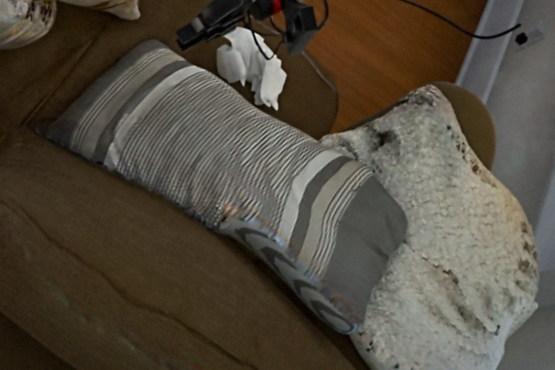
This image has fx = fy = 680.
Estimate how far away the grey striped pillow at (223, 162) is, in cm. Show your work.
True size: about 60.1 cm
Edges: (97, 78), (385, 269)
Size in the image = sqrt((385 - 97)^2 + (269 - 78)^2) = 346 px
Depth = focal length * true size / size in the image = 680 * 60.1 / 346 = 118.1 cm
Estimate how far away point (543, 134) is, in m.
1.790
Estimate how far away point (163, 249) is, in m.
0.912
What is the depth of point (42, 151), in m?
1.010
